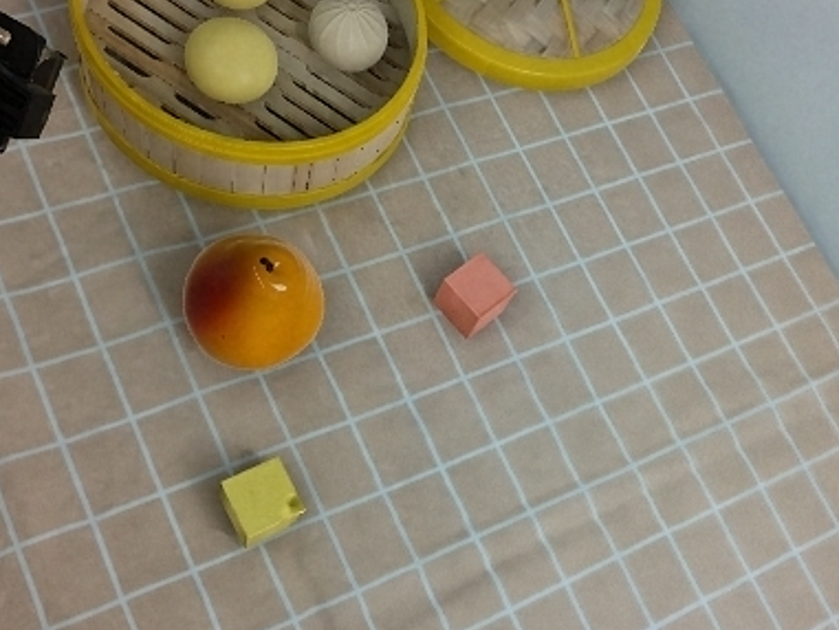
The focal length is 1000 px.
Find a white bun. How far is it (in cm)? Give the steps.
Location: (357, 34)
Edge pixels: (319, 2), (378, 61)
Span in pixels = sqrt((378 - 319)**2 + (61 - 2)**2) = 83 px
Actual span ~ 5.2 cm
Depth = focal length * actual span / span in pixels = 1000 * 5.2 / 83 = 62.7 cm
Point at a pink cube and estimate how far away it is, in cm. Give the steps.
Location: (476, 307)
Edge pixels: (447, 319), (500, 270)
Span in pixels = sqrt((500 - 447)**2 + (319 - 270)**2) = 72 px
Actual span ~ 4.7 cm
Depth = focal length * actual span / span in pixels = 1000 * 4.7 / 72 = 65.3 cm
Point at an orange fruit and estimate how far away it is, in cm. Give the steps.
Location: (263, 327)
Edge pixels: (182, 301), (323, 301)
Span in pixels = 323 - 182 = 141 px
Actual span ~ 7.8 cm
Depth = focal length * actual span / span in pixels = 1000 * 7.8 / 141 = 55.3 cm
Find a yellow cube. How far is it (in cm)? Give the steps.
Location: (254, 490)
Edge pixels: (229, 517), (292, 485)
Span in pixels = sqrt((292 - 229)**2 + (517 - 485)**2) = 71 px
Actual span ~ 4.1 cm
Depth = focal length * actual span / span in pixels = 1000 * 4.1 / 71 = 57.7 cm
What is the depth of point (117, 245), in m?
0.608
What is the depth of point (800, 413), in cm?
69.2
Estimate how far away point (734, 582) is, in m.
0.632
